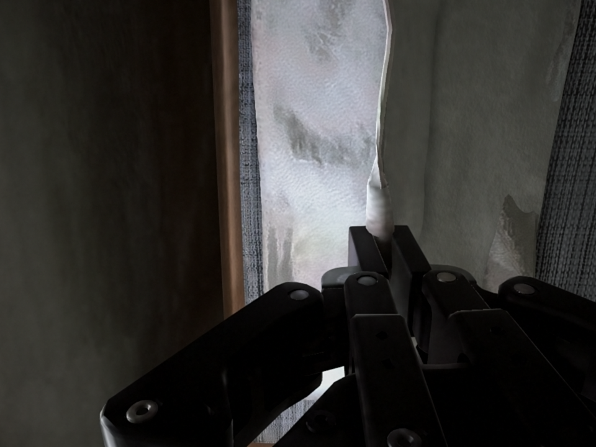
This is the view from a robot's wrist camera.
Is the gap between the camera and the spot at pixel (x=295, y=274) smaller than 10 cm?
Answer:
No.
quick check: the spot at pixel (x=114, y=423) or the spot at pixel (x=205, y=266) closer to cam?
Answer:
The spot at pixel (x=114, y=423).
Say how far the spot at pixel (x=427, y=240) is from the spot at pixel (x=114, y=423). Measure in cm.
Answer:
Approx. 19.2 cm.
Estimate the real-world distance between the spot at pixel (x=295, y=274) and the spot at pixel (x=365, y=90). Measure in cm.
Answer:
Approx. 11.0 cm.
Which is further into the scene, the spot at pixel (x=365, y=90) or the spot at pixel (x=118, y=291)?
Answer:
The spot at pixel (x=118, y=291).
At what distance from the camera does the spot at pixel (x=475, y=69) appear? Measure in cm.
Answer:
Approx. 22.1 cm.
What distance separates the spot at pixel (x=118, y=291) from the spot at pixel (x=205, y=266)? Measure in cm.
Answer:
Approx. 22.6 cm.
